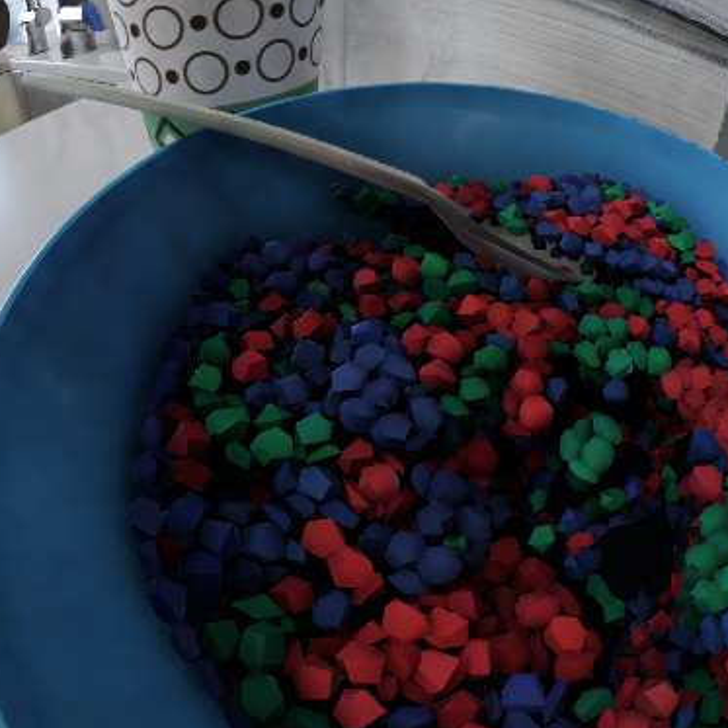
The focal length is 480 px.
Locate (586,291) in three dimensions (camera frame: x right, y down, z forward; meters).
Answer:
(0.051, -0.016, 0.101)

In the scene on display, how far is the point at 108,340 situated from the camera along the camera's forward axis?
2.86 inches

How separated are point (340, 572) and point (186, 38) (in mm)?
142

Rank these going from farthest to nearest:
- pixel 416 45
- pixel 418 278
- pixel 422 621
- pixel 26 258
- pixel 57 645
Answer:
1. pixel 416 45
2. pixel 26 258
3. pixel 418 278
4. pixel 422 621
5. pixel 57 645

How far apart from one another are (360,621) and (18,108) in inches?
39.74

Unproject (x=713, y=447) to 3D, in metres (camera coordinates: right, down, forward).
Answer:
(0.063, 0.016, 0.071)

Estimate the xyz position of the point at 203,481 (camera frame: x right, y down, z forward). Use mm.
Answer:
(-23, 17, 67)

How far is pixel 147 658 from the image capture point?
0.149 ft

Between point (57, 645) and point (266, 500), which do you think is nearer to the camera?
point (57, 645)

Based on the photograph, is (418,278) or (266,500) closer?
(266,500)

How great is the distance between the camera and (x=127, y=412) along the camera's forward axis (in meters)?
0.073

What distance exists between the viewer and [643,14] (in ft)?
0.446

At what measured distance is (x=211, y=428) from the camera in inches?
2.92

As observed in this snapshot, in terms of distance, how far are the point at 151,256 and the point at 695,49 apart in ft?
0.685

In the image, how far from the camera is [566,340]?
9.4cm

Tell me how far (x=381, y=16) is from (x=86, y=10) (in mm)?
450

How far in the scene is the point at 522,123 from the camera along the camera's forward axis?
0.401 feet

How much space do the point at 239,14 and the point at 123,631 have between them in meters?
0.147

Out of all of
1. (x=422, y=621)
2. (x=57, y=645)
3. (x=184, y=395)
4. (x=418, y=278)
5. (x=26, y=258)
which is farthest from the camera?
(x=26, y=258)

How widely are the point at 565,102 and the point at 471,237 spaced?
0.194 feet

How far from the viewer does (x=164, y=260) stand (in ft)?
0.288

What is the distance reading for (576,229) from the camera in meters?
0.107
